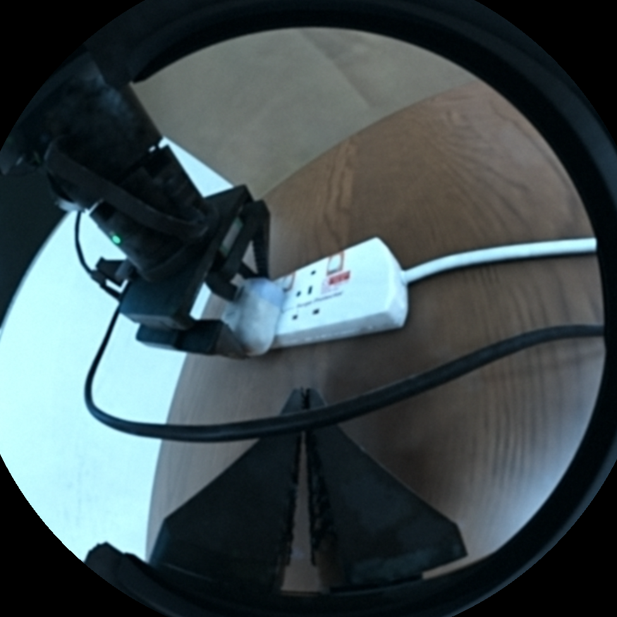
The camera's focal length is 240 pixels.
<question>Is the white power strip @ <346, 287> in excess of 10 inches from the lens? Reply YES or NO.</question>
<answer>NO</answer>
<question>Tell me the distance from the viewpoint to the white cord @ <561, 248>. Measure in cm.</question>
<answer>7.6</answer>
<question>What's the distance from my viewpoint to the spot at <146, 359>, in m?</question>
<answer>0.356</answer>
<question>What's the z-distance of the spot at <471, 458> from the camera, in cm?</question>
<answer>8.0</answer>
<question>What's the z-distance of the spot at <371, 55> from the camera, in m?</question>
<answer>0.228</answer>
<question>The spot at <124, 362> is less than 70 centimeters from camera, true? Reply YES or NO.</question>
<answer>YES</answer>
